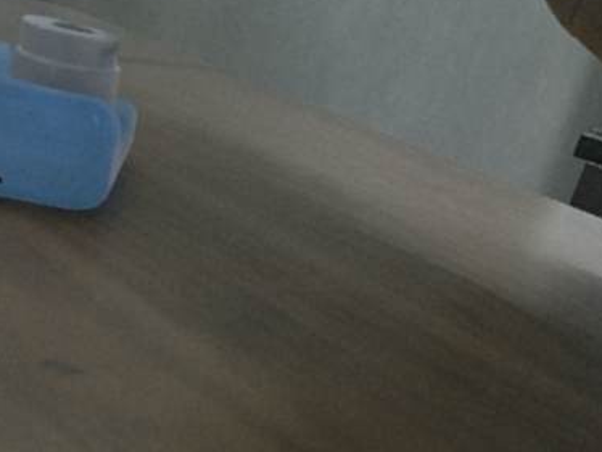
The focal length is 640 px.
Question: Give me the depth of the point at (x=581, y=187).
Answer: About 0.559 meters from the camera.

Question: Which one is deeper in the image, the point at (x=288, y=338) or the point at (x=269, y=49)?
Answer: The point at (x=269, y=49) is further away.

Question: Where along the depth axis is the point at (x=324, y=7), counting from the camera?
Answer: 0.889 meters, roughly.

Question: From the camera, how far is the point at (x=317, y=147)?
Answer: Close to 0.320 meters.

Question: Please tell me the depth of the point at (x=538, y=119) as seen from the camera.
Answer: About 1.775 meters from the camera.

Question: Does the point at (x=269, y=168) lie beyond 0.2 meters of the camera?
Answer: Yes

